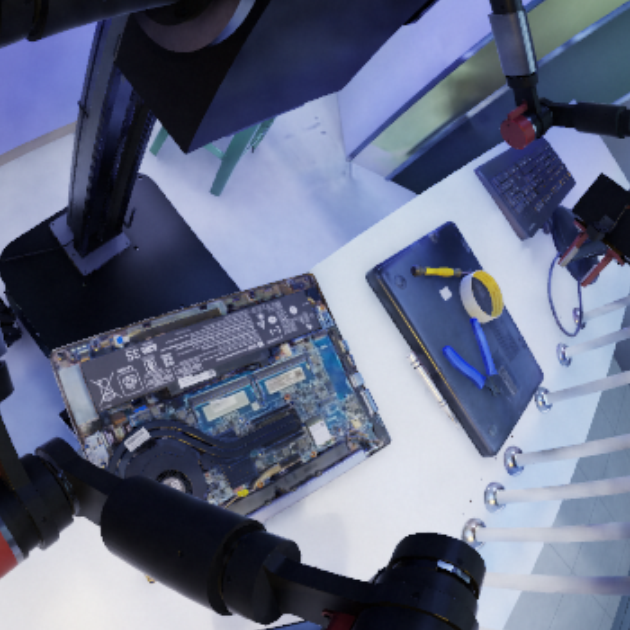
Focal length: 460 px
greater camera distance (the blue handled pliers at (486, 359), the black keyboard at (519, 195)):
the black keyboard
camera depth of the point at (566, 243):
982 mm
the point at (179, 350) distance from lens:
464 mm
